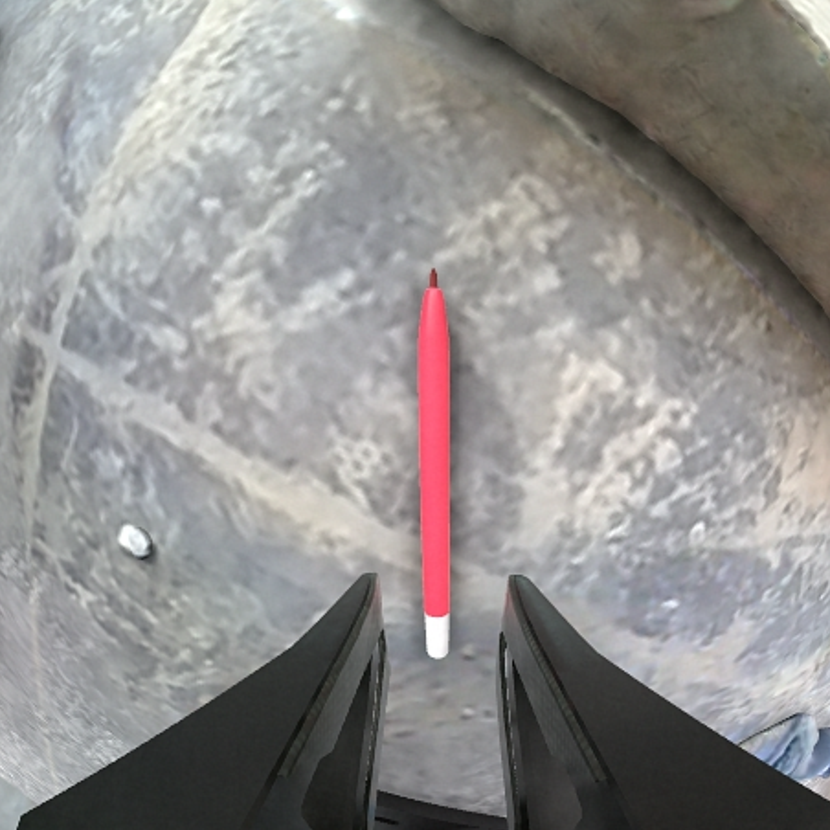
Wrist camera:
> Please find the distance between the surface at (x=476, y=120) and the gripper's fingertips.
The fingertips are 130 millimetres from the surface at (x=476, y=120).
> The surface at (x=634, y=28) — left of the gripper or not?
no
> Tell me which way, left or right, the TCP should go for the surface at (x=658, y=515).
From what I can see, right.
> Compute the displacement from the fingertips to the red marker pen seen at (x=434, y=397) in the end-effector frame.
The fingertips need to go 2 millimetres left, 27 millimetres up and 50 millimetres forward.
> Need the vertical delta between the gripper's pointing axis and the surface at (x=634, y=28) in gripper coordinates.
I'd say 125 millimetres up.
> How far in front of the end effector tip, along its axis, is the surface at (x=634, y=28)?
31 millimetres in the pointing direction.
